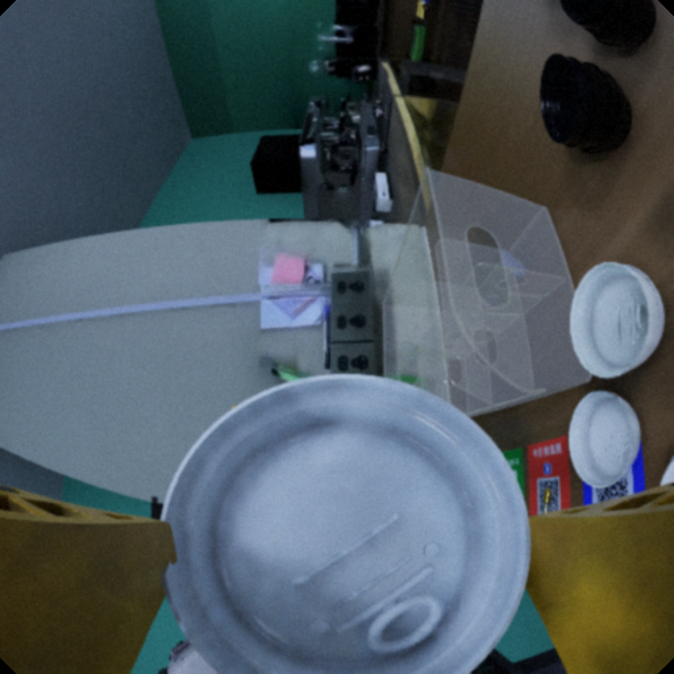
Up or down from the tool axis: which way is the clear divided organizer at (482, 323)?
up
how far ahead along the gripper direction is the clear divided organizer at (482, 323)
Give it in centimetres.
17.0
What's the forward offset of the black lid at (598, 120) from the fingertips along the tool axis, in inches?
2.6
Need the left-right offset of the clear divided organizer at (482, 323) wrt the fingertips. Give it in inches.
4.4 to the right
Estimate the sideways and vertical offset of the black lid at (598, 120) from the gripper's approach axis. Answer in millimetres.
195 to the right / 218 up
